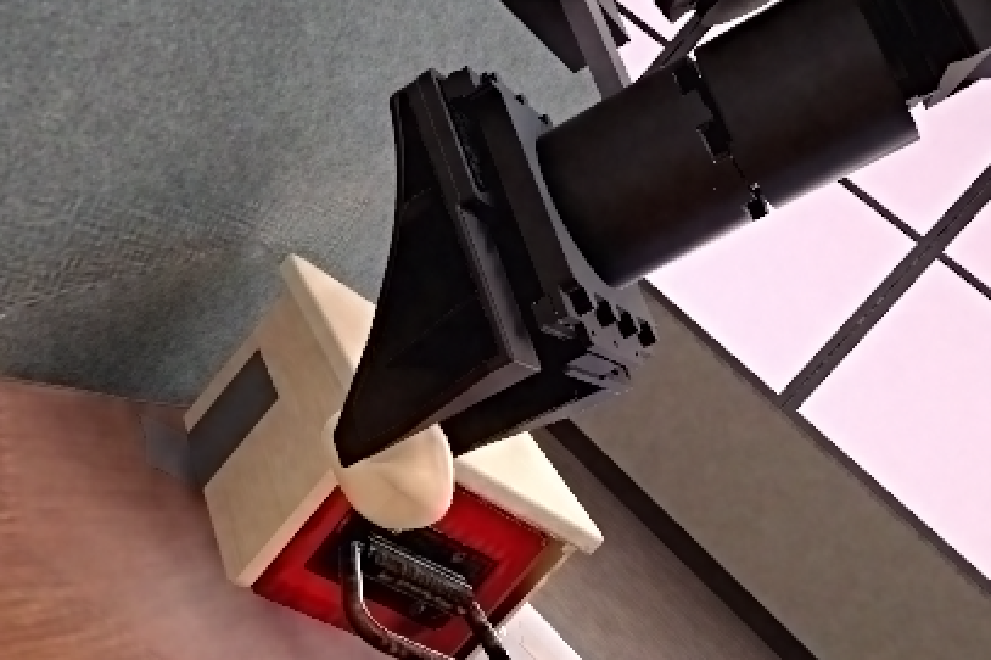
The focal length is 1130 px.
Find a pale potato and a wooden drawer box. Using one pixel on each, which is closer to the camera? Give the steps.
Pale potato: pixel (405, 471), depth ≈ 36.6 cm
Wooden drawer box: pixel (290, 371), depth ≈ 51.8 cm
Comparison: 36.6 < 51.8
Answer: pale potato
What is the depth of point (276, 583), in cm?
47.8
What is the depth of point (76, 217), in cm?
46.1
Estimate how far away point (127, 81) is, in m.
0.430
